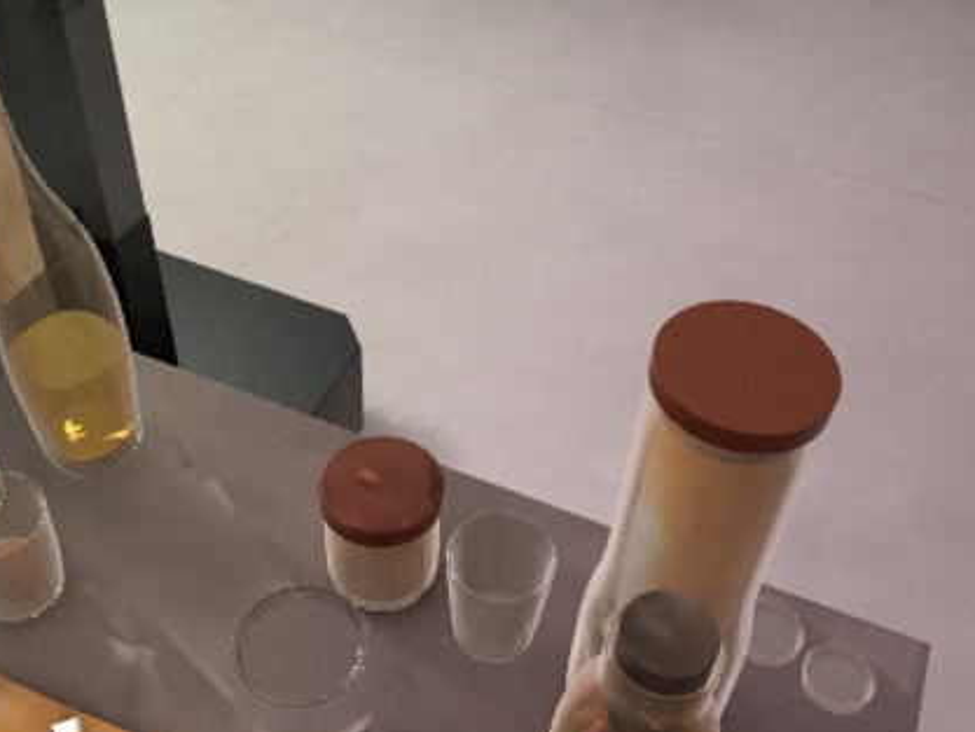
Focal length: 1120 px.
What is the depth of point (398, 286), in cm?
241.8
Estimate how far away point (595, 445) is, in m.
2.141
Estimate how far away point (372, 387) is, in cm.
221.0
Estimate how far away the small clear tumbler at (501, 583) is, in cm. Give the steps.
Actual span ≈ 11.0 cm
Opposite edges: (501, 512), (501, 661)
Span in pixels = 661 − 512 = 149 px
Distance from the camera = focal length × actual span / span in pixels = 1120 × 11.0 / 149 = 82.7 cm
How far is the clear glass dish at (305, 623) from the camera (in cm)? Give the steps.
Actual span ≈ 9.9 cm
Opposite edges: (252, 694), (347, 599)
Span in pixels = √((347 − 252)² + (694 − 599)²) = 134 px
Distance from the camera = focal length × actual span / span in pixels = 1120 × 9.9 / 134 = 82.7 cm
